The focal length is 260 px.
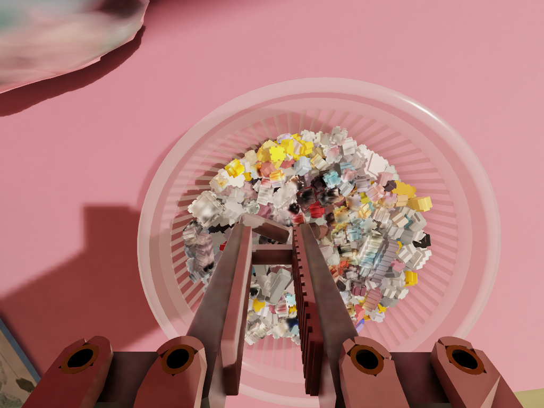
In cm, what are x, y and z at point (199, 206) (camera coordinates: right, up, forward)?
(-3.5, -0.1, 12.7)

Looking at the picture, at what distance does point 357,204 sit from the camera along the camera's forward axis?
130 mm

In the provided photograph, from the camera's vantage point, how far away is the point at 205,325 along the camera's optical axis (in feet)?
0.206

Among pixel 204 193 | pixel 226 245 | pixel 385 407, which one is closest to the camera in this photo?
pixel 385 407

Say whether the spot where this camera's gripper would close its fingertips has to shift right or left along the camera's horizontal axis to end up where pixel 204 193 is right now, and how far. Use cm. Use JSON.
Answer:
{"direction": "left", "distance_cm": 3.3}

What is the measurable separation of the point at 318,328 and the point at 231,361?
2.2 cm

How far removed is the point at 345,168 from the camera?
129 mm

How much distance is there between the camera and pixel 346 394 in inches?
1.76

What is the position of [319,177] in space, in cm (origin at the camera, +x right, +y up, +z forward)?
(2.4, 1.3, 13.3)

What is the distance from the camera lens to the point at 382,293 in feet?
0.486

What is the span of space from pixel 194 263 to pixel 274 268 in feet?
0.148

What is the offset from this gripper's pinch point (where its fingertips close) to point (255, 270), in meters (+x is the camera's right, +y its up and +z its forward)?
(-0.009, -0.017, 0.026)

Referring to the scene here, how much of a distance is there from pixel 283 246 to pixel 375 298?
0.066m

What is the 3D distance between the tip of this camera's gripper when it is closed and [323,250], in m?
0.035

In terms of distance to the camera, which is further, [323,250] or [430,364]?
[323,250]

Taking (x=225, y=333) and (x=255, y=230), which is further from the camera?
(x=255, y=230)

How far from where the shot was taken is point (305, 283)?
7.8cm

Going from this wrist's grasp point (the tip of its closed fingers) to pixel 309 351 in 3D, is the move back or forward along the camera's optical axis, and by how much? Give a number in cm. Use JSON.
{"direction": "back", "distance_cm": 5.2}

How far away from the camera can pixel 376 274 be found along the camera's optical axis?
0.140 m

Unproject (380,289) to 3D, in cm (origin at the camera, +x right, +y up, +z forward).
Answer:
(6.0, -4.8, 14.6)

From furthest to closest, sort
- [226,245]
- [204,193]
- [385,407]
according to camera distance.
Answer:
[204,193] > [226,245] > [385,407]

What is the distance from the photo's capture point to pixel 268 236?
13.1 centimetres

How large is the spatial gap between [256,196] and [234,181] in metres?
0.016

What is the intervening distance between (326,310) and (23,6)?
0.147 metres

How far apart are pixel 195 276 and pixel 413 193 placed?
0.119 metres

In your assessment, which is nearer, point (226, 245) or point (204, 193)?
point (226, 245)

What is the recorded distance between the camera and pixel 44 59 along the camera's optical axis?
11.1 centimetres
